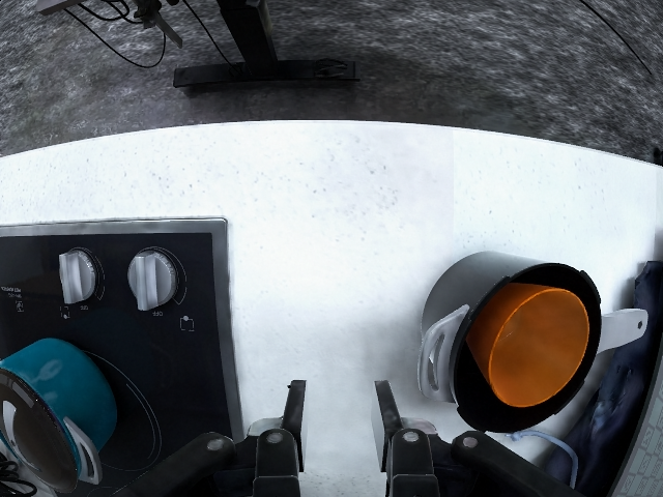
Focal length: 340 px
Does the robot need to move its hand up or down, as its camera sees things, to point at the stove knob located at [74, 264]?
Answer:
up
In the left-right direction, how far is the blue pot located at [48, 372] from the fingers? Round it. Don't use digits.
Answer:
left: twenty-one centimetres
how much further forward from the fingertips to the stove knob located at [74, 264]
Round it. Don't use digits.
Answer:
eight centimetres
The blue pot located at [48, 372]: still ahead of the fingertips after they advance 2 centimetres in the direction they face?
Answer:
yes
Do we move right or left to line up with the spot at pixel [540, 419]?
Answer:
right
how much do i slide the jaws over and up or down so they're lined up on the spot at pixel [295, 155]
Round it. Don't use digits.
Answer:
left: three centimetres / up: twelve centimetres
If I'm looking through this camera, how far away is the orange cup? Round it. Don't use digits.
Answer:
twenty-three centimetres
